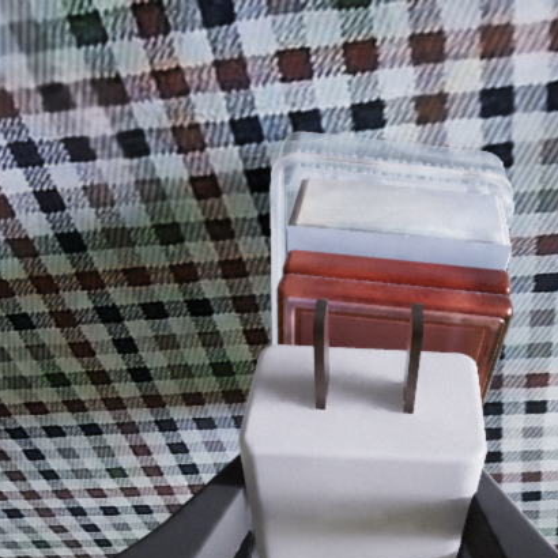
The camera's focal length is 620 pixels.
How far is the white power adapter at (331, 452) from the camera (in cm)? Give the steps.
Actual size ≈ 3.4 cm
Edges: (239, 448), (484, 459)
Size in pixels = √((484 - 239)² + (459 - 448)²) = 245 px
Distance = focal length · actual size / size in pixels = 620 · 3.4 / 245 = 8.6 cm
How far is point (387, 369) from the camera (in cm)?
9.8
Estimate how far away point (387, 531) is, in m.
0.098
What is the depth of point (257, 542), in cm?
10.4
